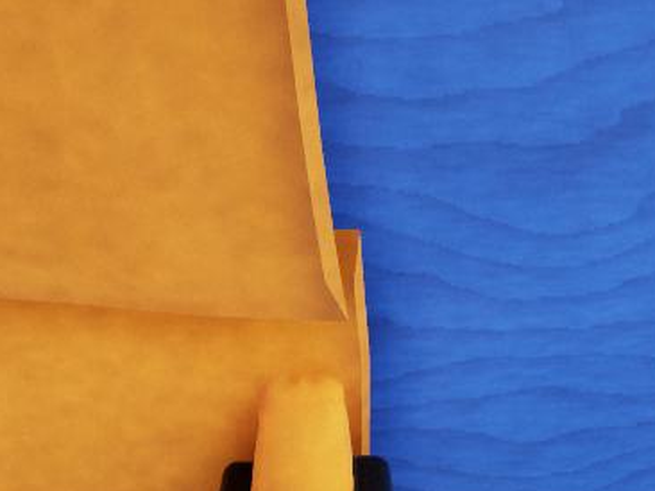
What's the distance to the spot at (612, 335) from the camera position? Answer in a sentence.
Answer:
Its depth is about 103 mm.
Say the depth of the spot at (81, 140). Tell me briefly.
Answer:
Estimated at 70 mm.
For my depth test, please say which of the spot at (646, 438) and the spot at (262, 198) is the farther object. Answer in a sentence.
Answer:
The more distant is the spot at (646, 438).
